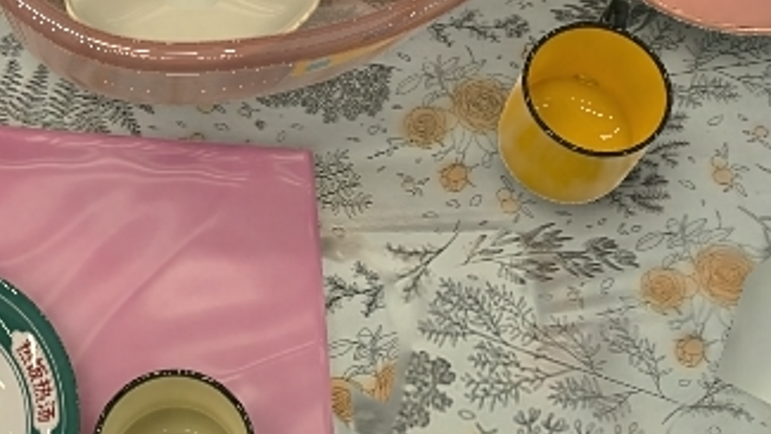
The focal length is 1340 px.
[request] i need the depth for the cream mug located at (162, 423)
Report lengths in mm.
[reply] Estimated at 774 mm.
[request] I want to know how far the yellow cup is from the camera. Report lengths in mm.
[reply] Looks like 864 mm.
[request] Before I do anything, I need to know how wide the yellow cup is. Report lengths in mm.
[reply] About 113 mm.
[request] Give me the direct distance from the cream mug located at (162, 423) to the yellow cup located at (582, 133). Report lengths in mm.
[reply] Looks like 325 mm.
